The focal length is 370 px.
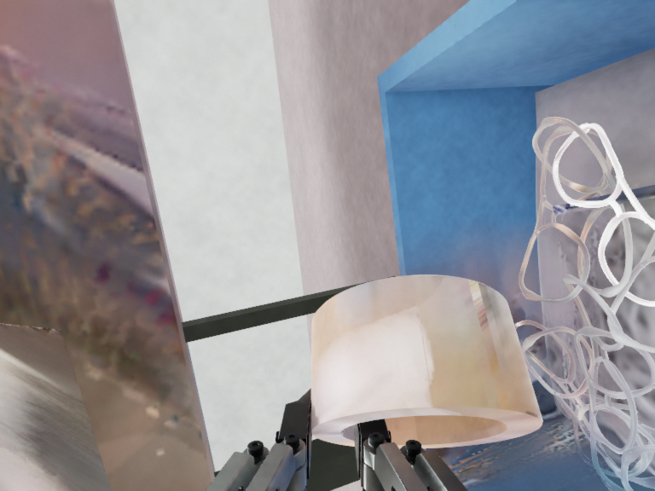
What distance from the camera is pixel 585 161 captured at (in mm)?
311

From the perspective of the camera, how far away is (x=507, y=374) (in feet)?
0.470

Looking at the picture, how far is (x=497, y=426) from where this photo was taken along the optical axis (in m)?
0.175

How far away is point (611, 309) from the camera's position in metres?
0.254

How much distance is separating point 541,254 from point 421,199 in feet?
0.458

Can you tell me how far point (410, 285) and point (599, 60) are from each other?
0.316 meters

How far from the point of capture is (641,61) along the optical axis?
278 mm

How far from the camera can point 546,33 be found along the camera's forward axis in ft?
0.807

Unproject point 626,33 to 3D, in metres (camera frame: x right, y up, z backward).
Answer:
(0.212, 0.150, -0.263)

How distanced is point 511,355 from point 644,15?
0.794 feet

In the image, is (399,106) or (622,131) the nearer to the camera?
(622,131)

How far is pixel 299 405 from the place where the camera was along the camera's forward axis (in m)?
0.166

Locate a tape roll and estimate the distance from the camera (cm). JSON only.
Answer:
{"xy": [472, 371], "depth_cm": 13.8}

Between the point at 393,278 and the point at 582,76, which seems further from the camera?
the point at 582,76

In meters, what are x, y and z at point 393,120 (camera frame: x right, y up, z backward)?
(0.063, 0.119, -0.354)

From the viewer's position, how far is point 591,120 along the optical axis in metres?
0.307

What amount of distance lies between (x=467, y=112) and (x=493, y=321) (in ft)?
0.926

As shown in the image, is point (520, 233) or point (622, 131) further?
point (520, 233)
